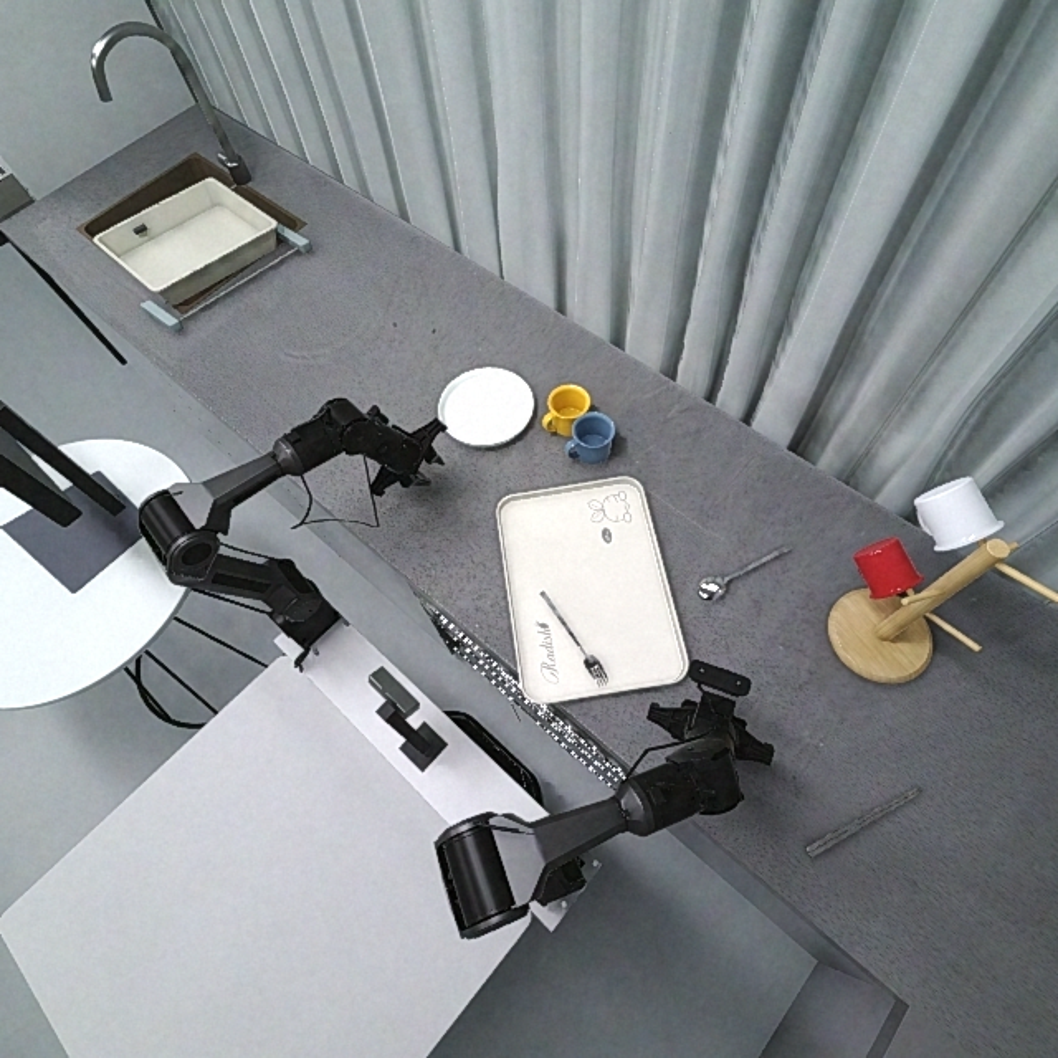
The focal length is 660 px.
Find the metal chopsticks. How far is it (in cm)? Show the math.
Position in the image: (814, 848)
Opposite edges: (808, 852), (922, 791)
Apparent size = √((922 - 808)² + (852 - 791)²) = 129 px
Physical size ≈ 18.5 cm
Depth = focal length · physical size / apparent size = 660 · 18.5 / 129 = 94.7 cm
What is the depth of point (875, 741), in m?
0.952
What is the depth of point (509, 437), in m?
1.207
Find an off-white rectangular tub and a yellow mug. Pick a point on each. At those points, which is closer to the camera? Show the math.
Off-white rectangular tub: at (217, 235), depth ≈ 154.2 cm
Yellow mug: at (564, 395), depth ≈ 121.6 cm
Depths: 121.6 < 154.2
Answer: yellow mug
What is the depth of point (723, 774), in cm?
67.0
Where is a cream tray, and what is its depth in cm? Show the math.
Position in the image: (637, 624)
Opposite edges: (574, 484), (607, 694)
Apparent size = √((607 - 574)² + (694 - 484)²) = 213 px
Physical size ≈ 37.1 cm
Depth = focal length · physical size / apparent size = 660 · 37.1 / 213 = 115.0 cm
